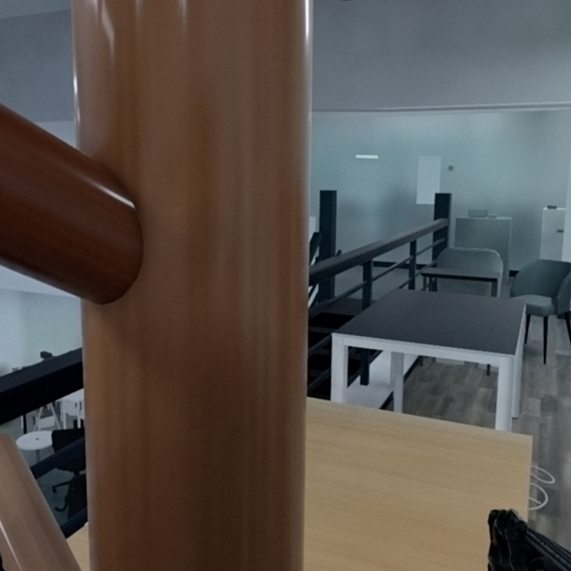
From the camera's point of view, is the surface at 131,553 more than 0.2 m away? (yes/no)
No
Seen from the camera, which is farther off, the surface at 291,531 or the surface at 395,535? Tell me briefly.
Farther: the surface at 395,535
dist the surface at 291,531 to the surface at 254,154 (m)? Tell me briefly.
I get 0.05 m.
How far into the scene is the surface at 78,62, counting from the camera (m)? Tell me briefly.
Approximately 0.07 m.
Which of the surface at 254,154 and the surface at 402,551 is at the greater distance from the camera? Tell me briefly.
It would be the surface at 402,551.
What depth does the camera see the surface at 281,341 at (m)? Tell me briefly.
It's about 0.08 m away.
